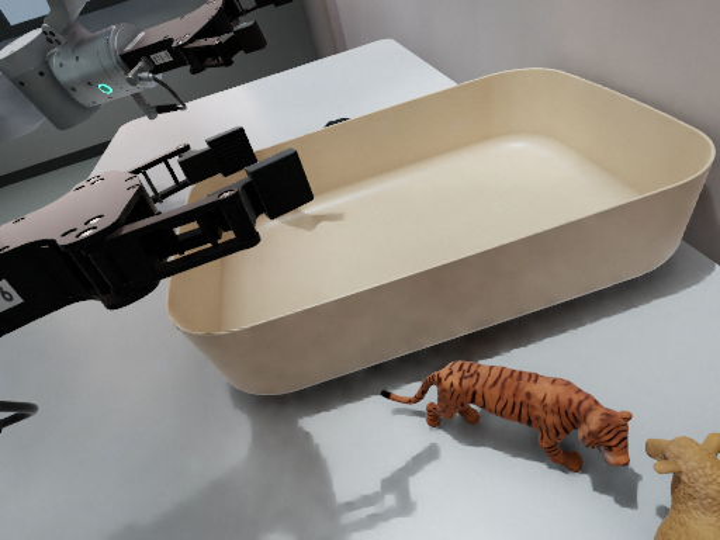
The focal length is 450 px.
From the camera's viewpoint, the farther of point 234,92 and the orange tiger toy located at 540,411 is point 234,92.
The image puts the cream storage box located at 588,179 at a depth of 15.5 in.
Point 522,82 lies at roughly 17.1 in from the camera.
